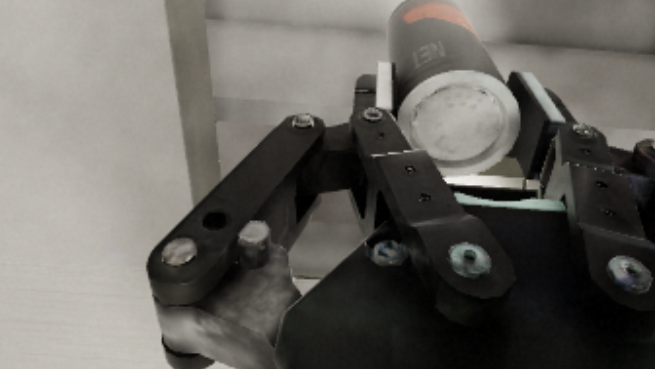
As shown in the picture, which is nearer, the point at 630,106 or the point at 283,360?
the point at 283,360

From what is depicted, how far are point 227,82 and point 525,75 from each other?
0.176 m

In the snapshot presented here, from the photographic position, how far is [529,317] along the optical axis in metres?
0.077

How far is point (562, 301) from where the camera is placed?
0.080 m

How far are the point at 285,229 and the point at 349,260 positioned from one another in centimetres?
3.0

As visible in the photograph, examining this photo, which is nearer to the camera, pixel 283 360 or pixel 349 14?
pixel 283 360

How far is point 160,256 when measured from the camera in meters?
0.084

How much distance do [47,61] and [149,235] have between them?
0.287 feet

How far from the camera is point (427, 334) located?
2.95 inches

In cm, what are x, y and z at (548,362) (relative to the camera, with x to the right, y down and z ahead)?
(3.3, 2.5, 7.2)

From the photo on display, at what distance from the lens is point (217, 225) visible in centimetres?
9.5

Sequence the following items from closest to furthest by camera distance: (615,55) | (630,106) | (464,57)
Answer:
1. (464,57)
2. (630,106)
3. (615,55)

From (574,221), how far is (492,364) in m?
0.034

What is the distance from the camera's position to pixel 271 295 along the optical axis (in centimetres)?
8.7

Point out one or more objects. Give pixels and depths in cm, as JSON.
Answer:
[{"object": "dark grey cylindrical container", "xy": [408, 32], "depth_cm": 17.3}]

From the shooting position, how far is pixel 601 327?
0.074 m

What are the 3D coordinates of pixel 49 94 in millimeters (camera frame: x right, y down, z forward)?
(-104, -36, 179)

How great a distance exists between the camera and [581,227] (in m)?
0.082
